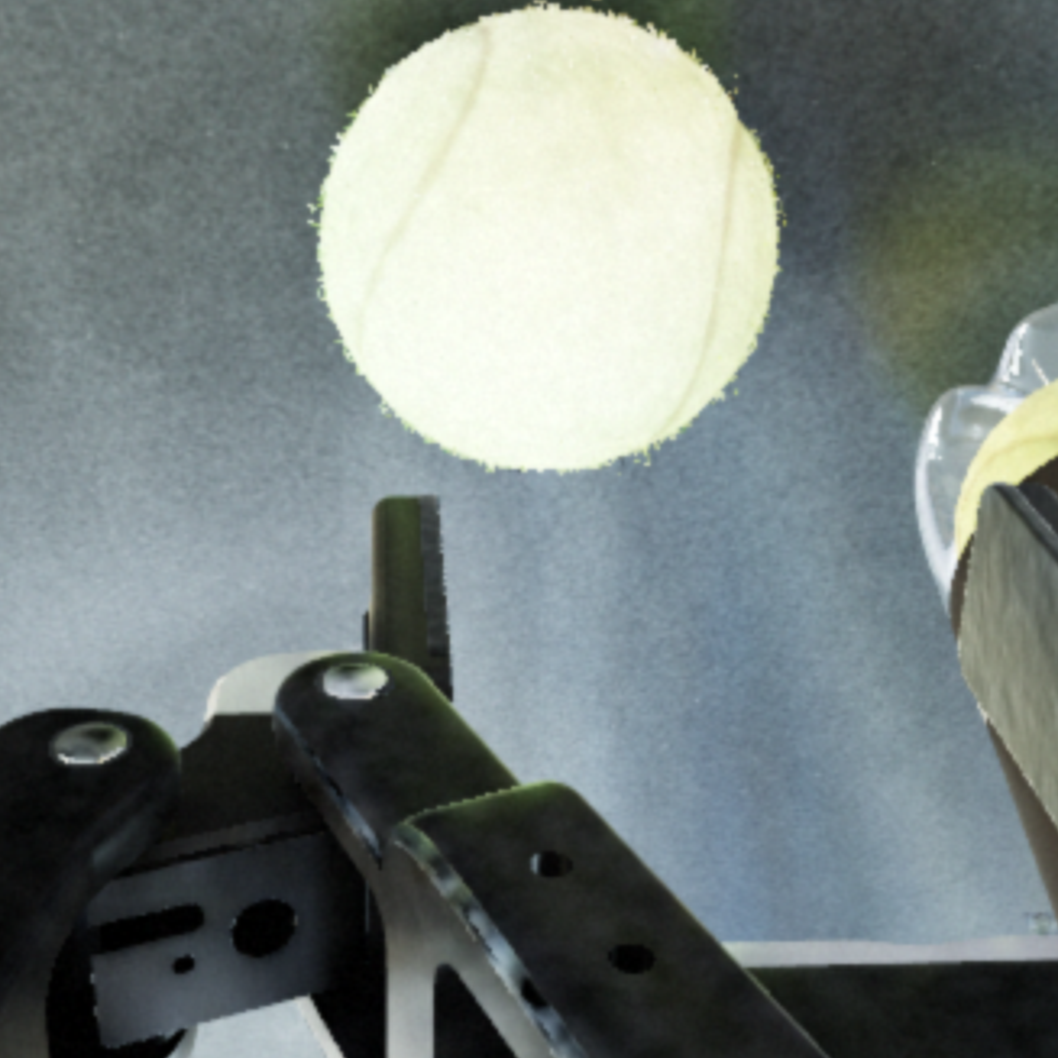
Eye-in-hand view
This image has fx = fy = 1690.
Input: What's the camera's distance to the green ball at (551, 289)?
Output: It's about 22.4 cm away.
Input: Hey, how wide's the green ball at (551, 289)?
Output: 6.5 cm, roughly.
